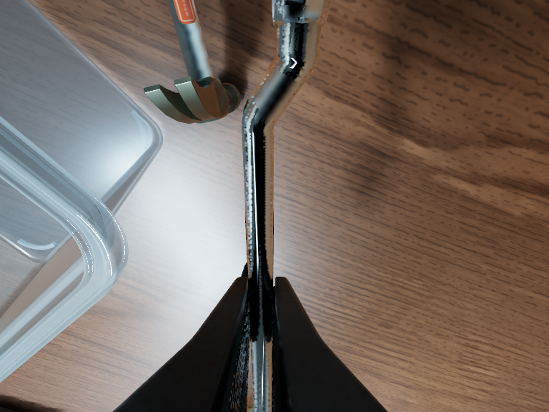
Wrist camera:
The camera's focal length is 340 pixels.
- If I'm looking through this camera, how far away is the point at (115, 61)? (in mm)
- The depth is 173 millimetres.
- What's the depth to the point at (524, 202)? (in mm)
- Close to 193 millimetres.
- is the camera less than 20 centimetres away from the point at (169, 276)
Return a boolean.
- False
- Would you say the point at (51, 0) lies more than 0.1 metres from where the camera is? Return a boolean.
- True
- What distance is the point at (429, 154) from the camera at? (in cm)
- Close to 18.4 centimetres.
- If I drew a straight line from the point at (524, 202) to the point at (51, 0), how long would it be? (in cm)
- 26.6 centimetres
